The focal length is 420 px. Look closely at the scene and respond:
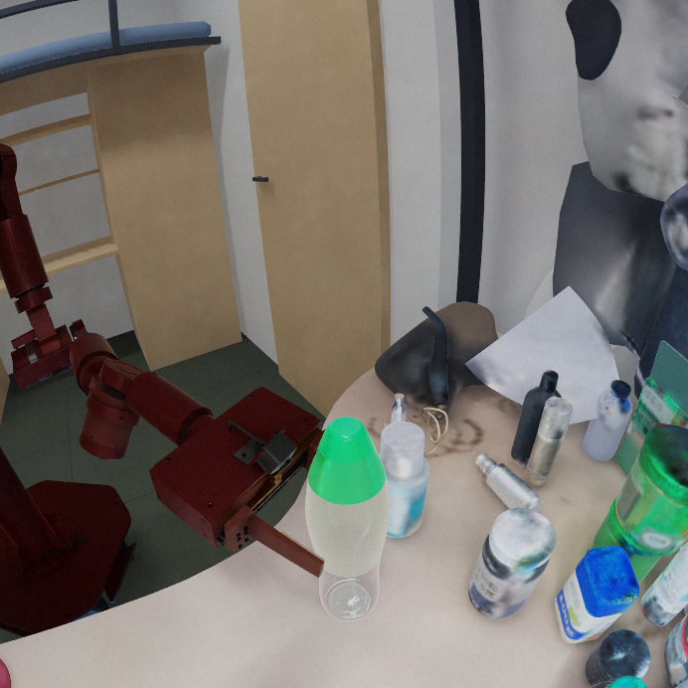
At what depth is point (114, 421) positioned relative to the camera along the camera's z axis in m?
0.39

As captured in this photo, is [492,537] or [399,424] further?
[399,424]

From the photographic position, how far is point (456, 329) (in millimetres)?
681

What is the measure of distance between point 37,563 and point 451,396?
1.18 meters

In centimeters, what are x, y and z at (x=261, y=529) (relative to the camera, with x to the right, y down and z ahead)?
(-6.0, 13.6, 28.6)

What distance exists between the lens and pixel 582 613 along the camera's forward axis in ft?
0.92

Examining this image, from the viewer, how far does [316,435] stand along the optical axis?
1.197 ft

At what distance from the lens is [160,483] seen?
0.30 metres

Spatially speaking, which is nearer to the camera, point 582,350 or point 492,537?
point 492,537

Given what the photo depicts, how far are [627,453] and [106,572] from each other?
1.19 meters

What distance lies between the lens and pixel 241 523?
0.28 m

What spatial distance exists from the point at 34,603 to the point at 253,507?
1018mm

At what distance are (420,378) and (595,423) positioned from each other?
276 mm

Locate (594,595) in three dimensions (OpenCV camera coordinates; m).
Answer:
(0.216, 0.204, 0.269)

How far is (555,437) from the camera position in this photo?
0.45m

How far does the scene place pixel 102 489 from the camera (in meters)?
1.15

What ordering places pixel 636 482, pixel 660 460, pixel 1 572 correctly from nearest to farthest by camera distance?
pixel 660 460
pixel 636 482
pixel 1 572
